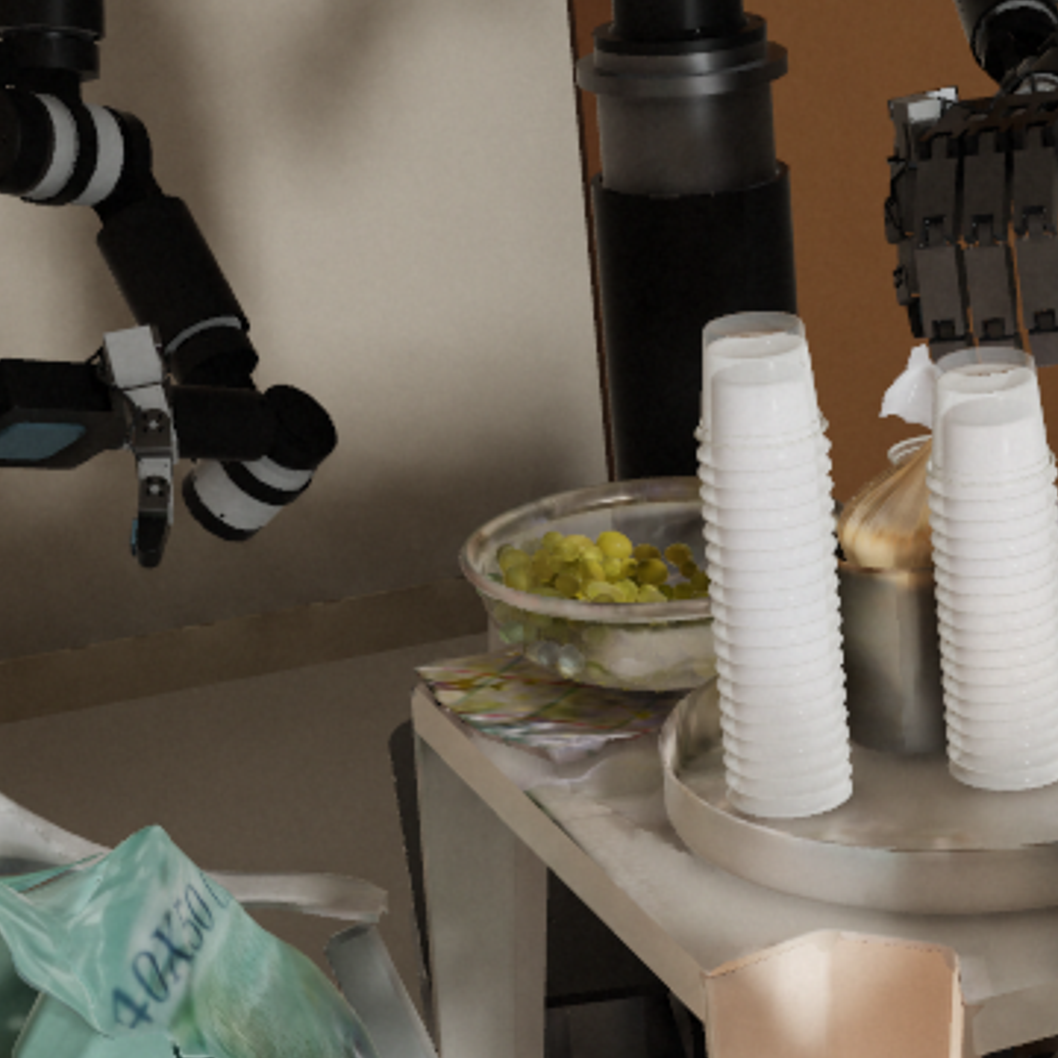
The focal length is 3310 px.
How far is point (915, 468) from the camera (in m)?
2.010
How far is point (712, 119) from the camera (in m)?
2.521
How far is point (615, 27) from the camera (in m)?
2.538
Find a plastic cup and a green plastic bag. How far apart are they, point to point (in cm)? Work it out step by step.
Plastic cup: at (991, 395), depth ≈ 186.4 cm
Green plastic bag: at (174, 1027), depth ≈ 186.6 cm
Offset across the image ≈ 58.2 cm
Depth offset = 186.6 − 186.4 = 0.2 cm
Distance = √(offset across the image² + depth offset²) = √(58.2² + 0.2²) = 58.2 cm
